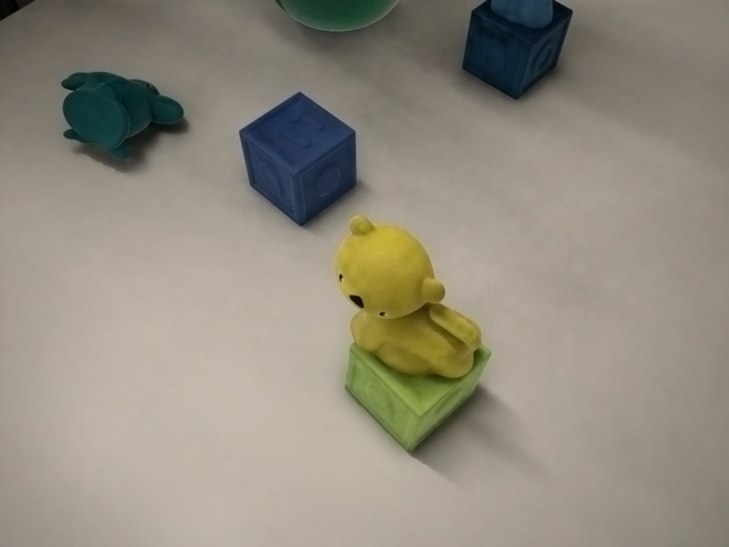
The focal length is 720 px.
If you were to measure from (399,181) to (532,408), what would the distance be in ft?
0.61

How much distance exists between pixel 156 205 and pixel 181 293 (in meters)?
0.08

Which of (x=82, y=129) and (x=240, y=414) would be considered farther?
(x=82, y=129)

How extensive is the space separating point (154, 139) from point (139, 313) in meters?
0.15

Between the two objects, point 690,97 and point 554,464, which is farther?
point 690,97

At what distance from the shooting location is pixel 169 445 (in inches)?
15.91

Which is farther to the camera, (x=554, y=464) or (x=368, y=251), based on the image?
(x=554, y=464)

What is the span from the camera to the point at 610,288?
0.46m

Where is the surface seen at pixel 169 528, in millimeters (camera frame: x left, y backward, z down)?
(102, -379, 134)

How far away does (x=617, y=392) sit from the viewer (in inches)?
16.68

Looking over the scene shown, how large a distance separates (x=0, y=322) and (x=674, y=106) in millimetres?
502

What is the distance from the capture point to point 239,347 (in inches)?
17.27

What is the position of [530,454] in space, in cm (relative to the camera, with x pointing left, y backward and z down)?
(-9.2, -40.2, 10.1)

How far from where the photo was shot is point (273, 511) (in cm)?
38.4

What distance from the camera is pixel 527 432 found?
0.41 metres

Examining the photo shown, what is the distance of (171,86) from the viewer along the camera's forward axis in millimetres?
566

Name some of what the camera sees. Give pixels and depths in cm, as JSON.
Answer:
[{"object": "light green block", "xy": [389, 394], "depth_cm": 37.4}, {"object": "teal toy", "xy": [129, 105], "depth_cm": 49.6}, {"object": "blue block", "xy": [315, 156], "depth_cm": 45.2}, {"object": "yellow toy animal", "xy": [433, 342], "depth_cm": 34.5}]

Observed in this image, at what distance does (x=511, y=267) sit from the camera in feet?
1.55
